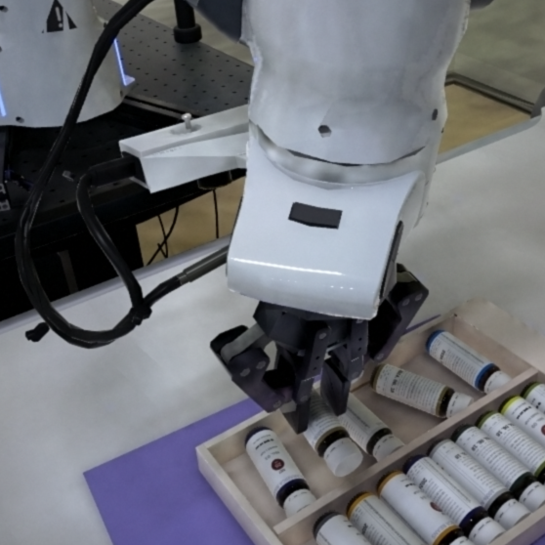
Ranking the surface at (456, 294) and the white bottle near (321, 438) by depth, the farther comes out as the surface at (456, 294).
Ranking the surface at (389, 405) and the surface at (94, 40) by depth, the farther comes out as the surface at (94, 40).
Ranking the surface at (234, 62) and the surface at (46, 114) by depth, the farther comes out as the surface at (234, 62).
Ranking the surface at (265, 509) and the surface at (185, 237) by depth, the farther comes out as the surface at (185, 237).
